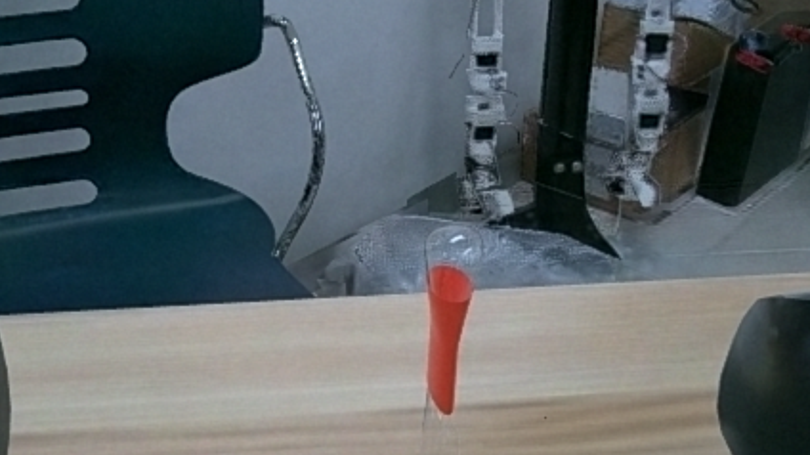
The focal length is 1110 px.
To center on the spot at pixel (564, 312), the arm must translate right.
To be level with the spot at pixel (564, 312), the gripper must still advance thirty-four centimetres.
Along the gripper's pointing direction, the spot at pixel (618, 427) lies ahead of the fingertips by twenty-seven centimetres.
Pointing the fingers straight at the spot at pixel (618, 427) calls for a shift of nine centimetres right and eleven centimetres down.
